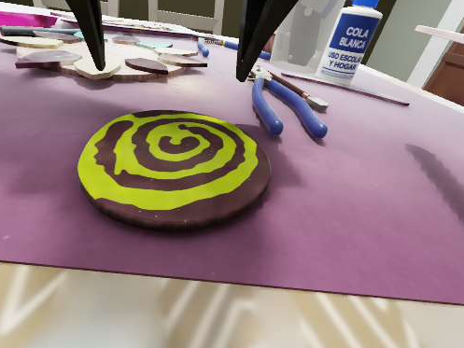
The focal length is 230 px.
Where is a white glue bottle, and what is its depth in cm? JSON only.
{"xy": [339, 61], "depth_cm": 34.9}
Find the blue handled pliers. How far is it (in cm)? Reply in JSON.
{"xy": [270, 118], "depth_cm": 18.5}
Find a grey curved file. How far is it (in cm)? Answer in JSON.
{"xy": [393, 101], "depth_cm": 31.8}
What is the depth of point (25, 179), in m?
0.113
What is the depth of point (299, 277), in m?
0.089
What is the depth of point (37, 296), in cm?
7.4
